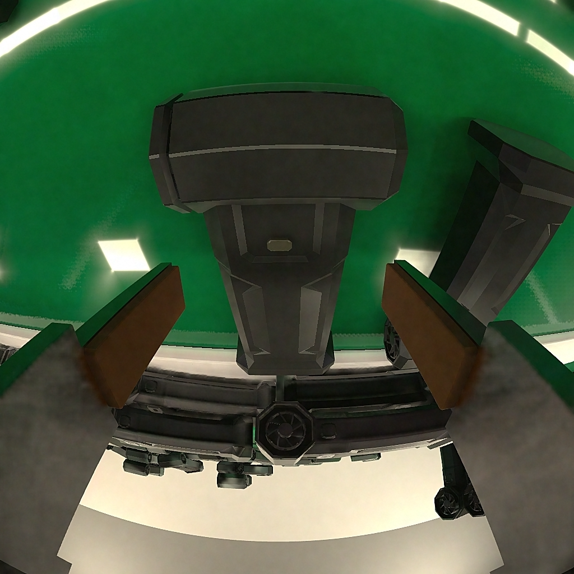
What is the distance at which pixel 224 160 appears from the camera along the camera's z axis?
2.51 inches

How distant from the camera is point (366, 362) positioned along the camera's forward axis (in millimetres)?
214

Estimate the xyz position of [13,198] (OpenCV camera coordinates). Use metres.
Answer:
(-0.155, -0.050, 0.100)

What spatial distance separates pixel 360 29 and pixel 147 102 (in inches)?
3.10

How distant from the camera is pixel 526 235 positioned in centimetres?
8.5

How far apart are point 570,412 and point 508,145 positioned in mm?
82

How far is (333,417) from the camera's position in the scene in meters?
0.17

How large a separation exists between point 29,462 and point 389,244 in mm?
152

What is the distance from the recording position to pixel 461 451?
0.132ft

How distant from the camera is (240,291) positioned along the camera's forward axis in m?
0.11

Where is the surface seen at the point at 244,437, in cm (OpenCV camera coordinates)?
(-3.4, 11.8, 19.8)

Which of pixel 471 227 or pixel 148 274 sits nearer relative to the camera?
pixel 148 274

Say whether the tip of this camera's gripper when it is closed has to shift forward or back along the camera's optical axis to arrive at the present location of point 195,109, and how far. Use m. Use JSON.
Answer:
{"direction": "back", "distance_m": 0.026}

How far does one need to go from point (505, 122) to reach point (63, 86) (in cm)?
18.2

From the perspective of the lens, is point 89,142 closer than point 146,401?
Yes

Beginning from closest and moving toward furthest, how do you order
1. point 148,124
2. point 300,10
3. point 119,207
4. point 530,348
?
point 530,348
point 300,10
point 148,124
point 119,207

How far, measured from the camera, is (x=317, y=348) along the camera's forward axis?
0.499 ft

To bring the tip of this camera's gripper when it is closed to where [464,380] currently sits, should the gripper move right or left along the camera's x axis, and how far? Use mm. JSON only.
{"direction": "right", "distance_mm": 34}

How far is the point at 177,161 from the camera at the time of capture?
0.207 feet

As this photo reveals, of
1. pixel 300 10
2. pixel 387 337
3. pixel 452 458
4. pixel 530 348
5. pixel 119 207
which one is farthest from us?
pixel 452 458

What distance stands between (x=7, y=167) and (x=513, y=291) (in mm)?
275

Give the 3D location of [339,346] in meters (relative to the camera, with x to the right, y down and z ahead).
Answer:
(0.042, 0.048, 0.219)

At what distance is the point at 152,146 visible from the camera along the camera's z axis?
61mm

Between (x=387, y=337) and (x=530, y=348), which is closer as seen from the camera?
(x=530, y=348)

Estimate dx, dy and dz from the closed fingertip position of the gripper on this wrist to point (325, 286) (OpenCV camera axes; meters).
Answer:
(0.017, 0.000, 0.025)

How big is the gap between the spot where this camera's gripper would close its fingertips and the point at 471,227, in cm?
8.2

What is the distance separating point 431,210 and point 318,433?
14.8 cm
